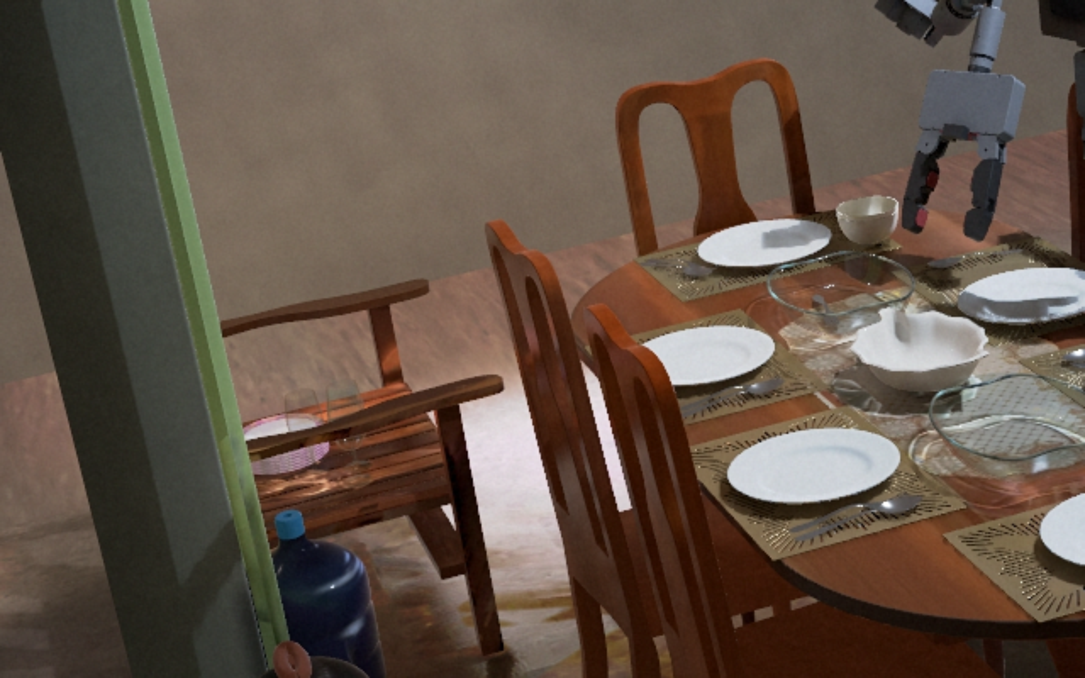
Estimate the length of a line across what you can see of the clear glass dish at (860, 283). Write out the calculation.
True size ≈ 24.9 cm
Edge pixels: (769, 294), (911, 294)
Apparent size = 911 − 769 = 142 px
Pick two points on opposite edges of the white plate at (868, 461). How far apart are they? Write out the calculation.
True size ≈ 25.9 cm
Edge pixels: (731, 466), (898, 466)
Apparent size = 898 − 731 = 167 px
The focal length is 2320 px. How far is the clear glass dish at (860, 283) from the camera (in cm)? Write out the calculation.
Depth = focal length × true size ÷ apparent size = 2320 × 24.9 ÷ 142 = 406.8 cm
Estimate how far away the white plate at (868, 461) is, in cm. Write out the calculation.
Depth = focal length × true size ÷ apparent size = 2320 × 25.9 ÷ 167 = 359.8 cm
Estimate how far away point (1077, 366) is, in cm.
373.1
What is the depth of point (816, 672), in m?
3.61
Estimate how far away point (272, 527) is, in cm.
467.3
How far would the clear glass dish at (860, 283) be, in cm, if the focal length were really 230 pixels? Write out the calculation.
Depth = focal length × true size ÷ apparent size = 230 × 24.9 ÷ 142 = 40.3 cm
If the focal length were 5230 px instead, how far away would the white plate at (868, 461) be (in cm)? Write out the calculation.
Depth = focal length × true size ÷ apparent size = 5230 × 25.9 ÷ 167 = 811.1 cm
